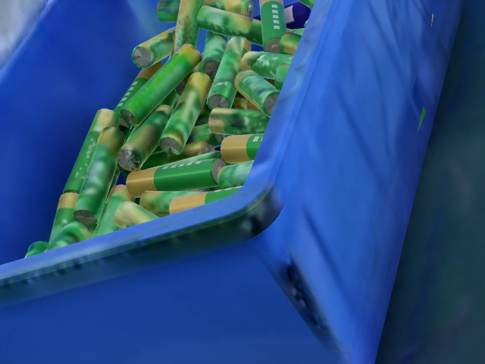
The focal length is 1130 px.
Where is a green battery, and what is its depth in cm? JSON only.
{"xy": [161, 42], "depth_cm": 49.4}
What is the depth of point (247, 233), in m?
0.26
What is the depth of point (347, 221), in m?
0.32
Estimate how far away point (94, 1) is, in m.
0.49
